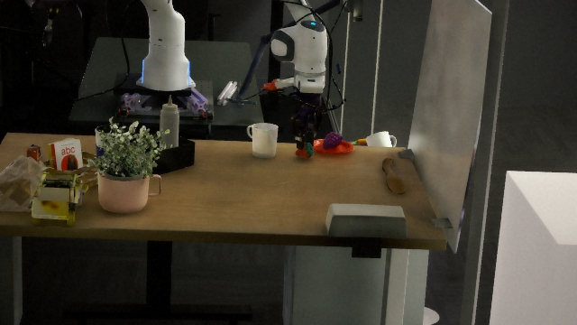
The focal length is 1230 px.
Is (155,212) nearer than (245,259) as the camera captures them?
Yes

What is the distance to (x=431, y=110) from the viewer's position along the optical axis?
133.19 inches

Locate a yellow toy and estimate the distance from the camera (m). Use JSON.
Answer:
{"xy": [65, 190], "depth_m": 2.856}

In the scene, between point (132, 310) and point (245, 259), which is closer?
point (132, 310)

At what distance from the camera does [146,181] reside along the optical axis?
9.843ft

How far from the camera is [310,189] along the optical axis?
324.5 centimetres

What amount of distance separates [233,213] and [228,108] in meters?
0.981

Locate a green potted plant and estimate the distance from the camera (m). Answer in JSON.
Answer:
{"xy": [125, 173], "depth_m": 2.994}

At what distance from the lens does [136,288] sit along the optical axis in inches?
173.48

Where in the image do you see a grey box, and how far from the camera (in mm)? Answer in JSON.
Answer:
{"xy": [349, 225], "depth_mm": 2917}

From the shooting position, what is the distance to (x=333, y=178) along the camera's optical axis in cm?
334.0

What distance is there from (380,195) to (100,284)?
1.544 metres

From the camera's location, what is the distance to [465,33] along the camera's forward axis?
308.1 cm

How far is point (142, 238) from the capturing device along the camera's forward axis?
2912mm

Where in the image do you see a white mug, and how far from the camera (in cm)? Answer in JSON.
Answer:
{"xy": [268, 143], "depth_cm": 346.2}

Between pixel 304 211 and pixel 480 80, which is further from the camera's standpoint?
pixel 304 211

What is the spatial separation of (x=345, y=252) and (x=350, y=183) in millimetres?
282

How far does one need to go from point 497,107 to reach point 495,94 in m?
0.030

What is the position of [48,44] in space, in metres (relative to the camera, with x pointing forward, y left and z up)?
(3.571, 0.697, 0.341)

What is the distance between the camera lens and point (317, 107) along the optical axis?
10.946ft

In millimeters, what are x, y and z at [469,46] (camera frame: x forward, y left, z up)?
(3033, -445, 285)

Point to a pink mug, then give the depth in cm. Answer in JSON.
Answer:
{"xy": [132, 190], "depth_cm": 297.3}
